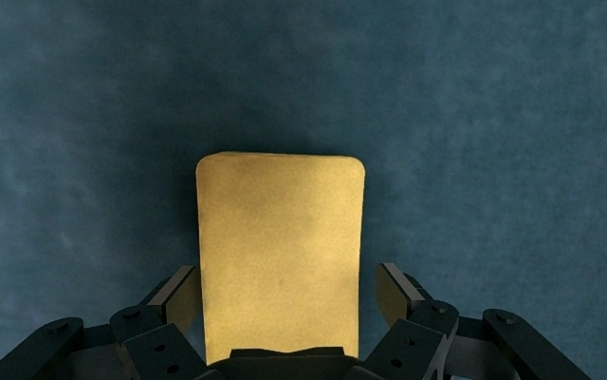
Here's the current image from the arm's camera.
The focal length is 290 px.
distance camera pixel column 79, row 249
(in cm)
15.6 cm.
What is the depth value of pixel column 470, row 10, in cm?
I'd say 14.6 cm.
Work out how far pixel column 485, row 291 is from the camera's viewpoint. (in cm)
Its depth is about 17.4 cm.
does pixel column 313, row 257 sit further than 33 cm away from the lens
No
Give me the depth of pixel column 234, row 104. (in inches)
Approximately 5.8 in.
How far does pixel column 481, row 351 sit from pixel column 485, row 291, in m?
Roughly 0.101 m in a straight line.
